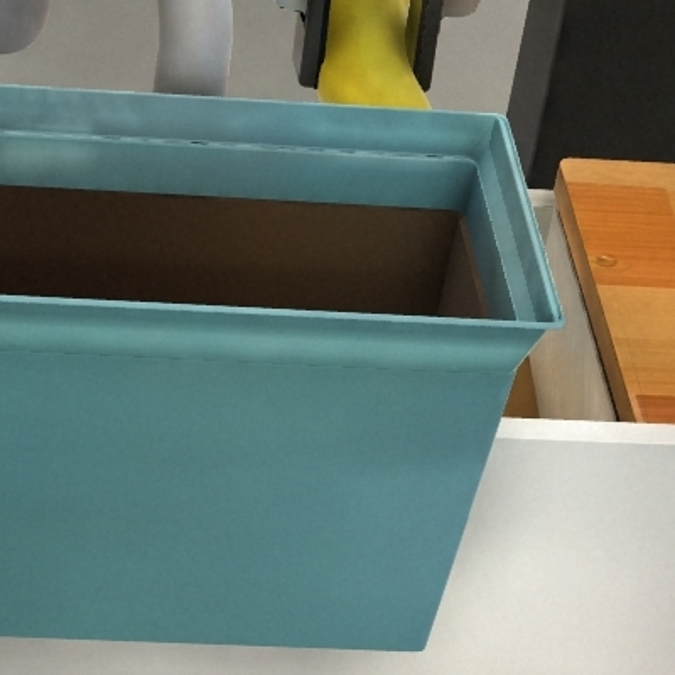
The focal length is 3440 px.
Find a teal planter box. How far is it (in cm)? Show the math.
Location: (31, 383)
Endpoints: (112, 641), (132, 91)
Size in the image = √((132 - 112)² + (641 - 91)²) = 550 px
Real size ≈ 14.5 cm
Depth = focal length × real size / size in the image = 3440 × 14.5 / 550 = 90.7 cm
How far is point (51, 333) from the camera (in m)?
0.835
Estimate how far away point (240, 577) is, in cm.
89.6
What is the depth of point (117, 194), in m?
0.912
